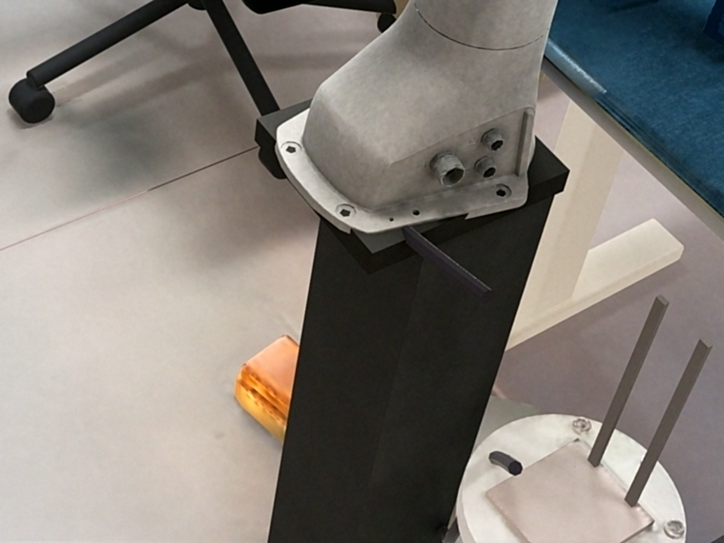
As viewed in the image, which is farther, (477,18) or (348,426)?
(348,426)

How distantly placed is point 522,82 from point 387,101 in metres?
0.108

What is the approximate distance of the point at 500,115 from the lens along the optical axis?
1.193m

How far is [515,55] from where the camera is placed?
116.6 cm

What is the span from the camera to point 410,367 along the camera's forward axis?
1.390 metres

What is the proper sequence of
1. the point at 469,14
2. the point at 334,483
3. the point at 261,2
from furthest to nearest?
the point at 261,2
the point at 334,483
the point at 469,14

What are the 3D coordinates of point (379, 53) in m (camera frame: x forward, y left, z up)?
(1.203, -0.014, 0.172)

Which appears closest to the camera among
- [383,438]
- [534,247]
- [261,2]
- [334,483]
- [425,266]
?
[425,266]

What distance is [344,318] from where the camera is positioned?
1429 millimetres

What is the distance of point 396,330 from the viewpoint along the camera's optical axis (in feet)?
4.435

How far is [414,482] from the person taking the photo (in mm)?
1577

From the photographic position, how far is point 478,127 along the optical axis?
119.1cm

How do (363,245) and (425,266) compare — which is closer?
(363,245)

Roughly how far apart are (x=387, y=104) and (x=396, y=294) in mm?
209

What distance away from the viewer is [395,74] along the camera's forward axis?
3.893 ft

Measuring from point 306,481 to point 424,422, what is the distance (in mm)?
209

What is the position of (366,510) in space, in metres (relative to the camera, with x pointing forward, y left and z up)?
(1.555, -0.004, -0.243)

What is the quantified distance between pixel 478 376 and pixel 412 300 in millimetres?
210

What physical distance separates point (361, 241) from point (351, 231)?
1.4cm

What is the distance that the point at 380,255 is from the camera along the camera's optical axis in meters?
1.193

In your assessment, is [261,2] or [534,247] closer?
[534,247]

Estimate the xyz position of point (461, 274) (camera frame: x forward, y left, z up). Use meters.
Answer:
(1.148, -0.075, -0.002)

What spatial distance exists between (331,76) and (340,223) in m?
0.121
